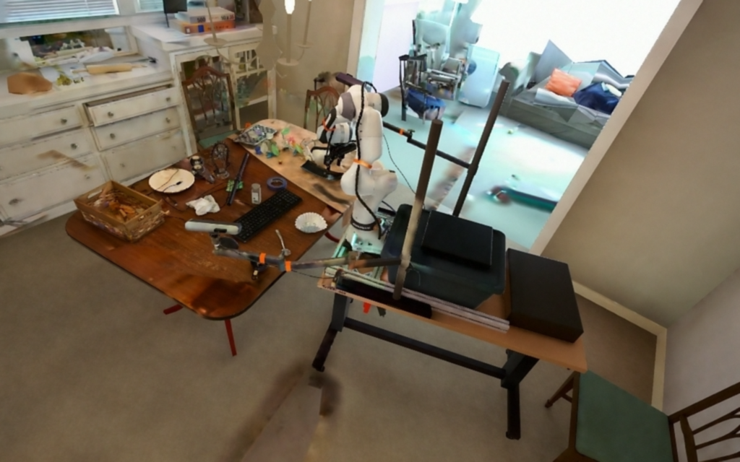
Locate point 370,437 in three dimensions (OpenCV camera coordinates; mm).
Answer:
(2, 1076, 1934)

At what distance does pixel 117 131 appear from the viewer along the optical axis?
110.70 inches

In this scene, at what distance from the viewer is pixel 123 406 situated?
1866 millimetres

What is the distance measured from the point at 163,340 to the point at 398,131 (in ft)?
5.84

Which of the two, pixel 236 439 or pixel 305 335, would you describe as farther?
pixel 305 335

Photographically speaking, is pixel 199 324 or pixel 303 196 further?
pixel 199 324

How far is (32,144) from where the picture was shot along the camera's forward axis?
2.42 meters

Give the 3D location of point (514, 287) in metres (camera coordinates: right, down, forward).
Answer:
(0.643, 0.253, 1.659)

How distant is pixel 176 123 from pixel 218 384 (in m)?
2.25

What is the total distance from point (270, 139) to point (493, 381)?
212.1 centimetres

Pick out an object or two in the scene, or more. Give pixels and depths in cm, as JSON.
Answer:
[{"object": "laptop", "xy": [442, 234], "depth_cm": 164.9}, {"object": "wicker wooden crate", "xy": [111, 223], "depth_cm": 163.6}, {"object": "chair", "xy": [616, 412], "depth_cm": 176.5}, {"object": "black box", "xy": [550, 301], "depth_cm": 162.8}, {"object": "black keyboard", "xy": [274, 212], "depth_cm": 195.7}, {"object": "white furniture", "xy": [85, 177], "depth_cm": 275.7}]

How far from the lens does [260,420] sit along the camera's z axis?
191.6 centimetres

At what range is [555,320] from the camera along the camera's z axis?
1551 mm

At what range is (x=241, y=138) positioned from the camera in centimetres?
245.9

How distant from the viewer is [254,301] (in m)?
1.55

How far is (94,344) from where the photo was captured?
207.8 centimetres

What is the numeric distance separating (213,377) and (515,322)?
5.262 feet
